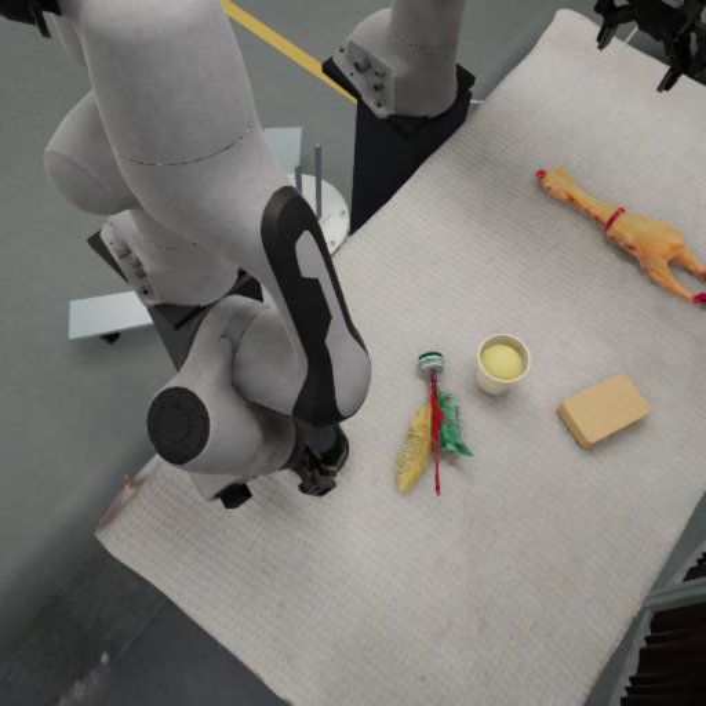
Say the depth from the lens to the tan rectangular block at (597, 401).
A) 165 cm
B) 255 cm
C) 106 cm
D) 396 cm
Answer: C
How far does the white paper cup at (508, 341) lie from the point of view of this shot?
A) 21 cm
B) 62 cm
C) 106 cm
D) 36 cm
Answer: C
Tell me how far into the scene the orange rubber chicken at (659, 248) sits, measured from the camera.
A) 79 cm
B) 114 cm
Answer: B
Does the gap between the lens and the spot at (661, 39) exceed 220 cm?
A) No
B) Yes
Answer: A
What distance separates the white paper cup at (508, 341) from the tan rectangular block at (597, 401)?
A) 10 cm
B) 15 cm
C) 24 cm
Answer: B
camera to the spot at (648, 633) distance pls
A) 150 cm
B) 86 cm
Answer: A
